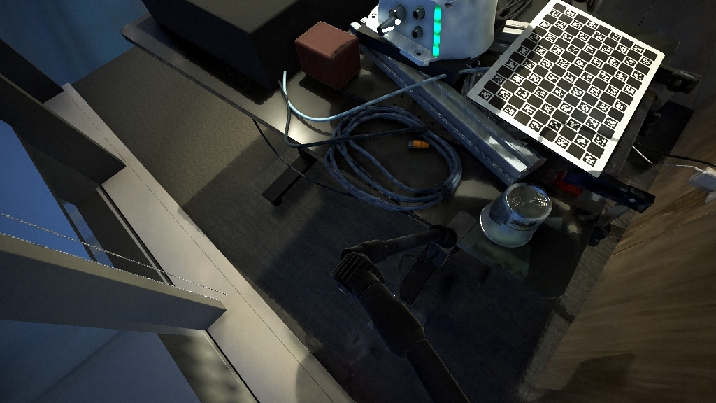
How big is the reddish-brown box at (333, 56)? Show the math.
Actual span ~ 12.1 cm
Opposite edges: (298, 37), (359, 70)
Apparent span = sqrt((359 - 298)**2 + (70 - 37)**2) = 69 px
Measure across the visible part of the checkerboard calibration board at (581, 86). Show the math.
Actual span ~ 20.1 cm
Opposite edges: (512, 43), (631, 117)
Apparent span = sqrt((631 - 512)**2 + (117 - 43)**2) = 140 px
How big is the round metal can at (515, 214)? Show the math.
Actual span ~ 9.2 cm
Opposite edges: (490, 240), (542, 188)
Apparent span = sqrt((542 - 490)**2 + (240 - 188)**2) = 74 px
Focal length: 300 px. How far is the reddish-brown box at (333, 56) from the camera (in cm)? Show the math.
Depth = focal length * actual span / apparent span = 300 * 12.1 / 69 = 52.6 cm
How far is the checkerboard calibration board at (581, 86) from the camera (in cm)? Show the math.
Depth = focal length * actual span / apparent span = 300 * 20.1 / 140 = 43.1 cm
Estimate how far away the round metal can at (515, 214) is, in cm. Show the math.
Depth = focal length * actual span / apparent span = 300 * 9.2 / 74 = 37.3 cm
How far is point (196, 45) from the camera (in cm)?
66.7
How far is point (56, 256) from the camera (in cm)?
59.1
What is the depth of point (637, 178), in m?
1.275
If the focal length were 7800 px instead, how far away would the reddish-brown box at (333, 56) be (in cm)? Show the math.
Depth = focal length * actual span / apparent span = 7800 * 12.1 / 69 = 1367.8 cm
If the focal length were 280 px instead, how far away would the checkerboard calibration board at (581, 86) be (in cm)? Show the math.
Depth = focal length * actual span / apparent span = 280 * 20.1 / 140 = 40.2 cm
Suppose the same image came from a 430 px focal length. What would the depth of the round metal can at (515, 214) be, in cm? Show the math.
Depth = focal length * actual span / apparent span = 430 * 9.2 / 74 = 53.5 cm
